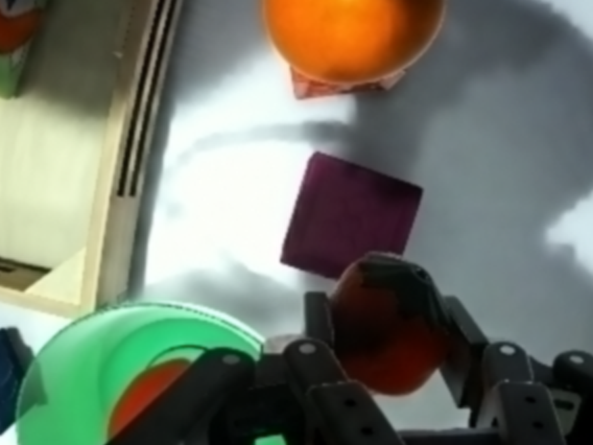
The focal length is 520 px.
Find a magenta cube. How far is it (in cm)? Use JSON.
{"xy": [331, 225], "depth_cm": 24.0}
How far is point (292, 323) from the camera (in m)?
0.302
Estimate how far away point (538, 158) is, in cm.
28.4
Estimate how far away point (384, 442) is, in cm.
8.7
